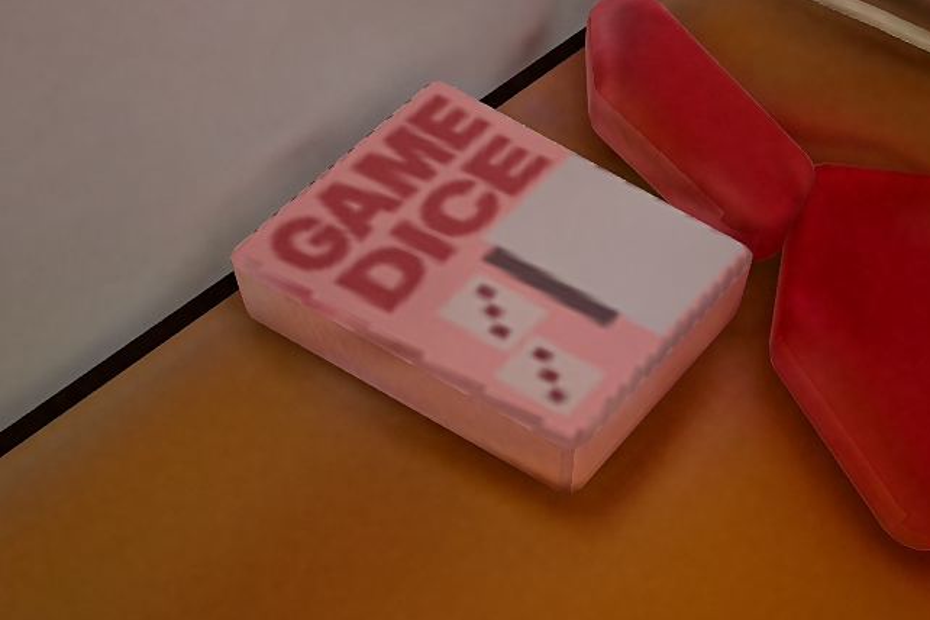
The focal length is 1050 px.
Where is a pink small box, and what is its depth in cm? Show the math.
Position in the image: (606, 302)
Opposite edges: (316, 178), (676, 382)
Span in pixels = sqrt((676 - 316)^2 + (382 - 178)^2) = 414 px
Actual span: about 6.9 cm
Depth = focal length * actual span / span in pixels = 1050 * 6.9 / 414 = 17.5 cm
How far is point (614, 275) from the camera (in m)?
0.168
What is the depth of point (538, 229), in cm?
17.3
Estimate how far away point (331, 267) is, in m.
0.166
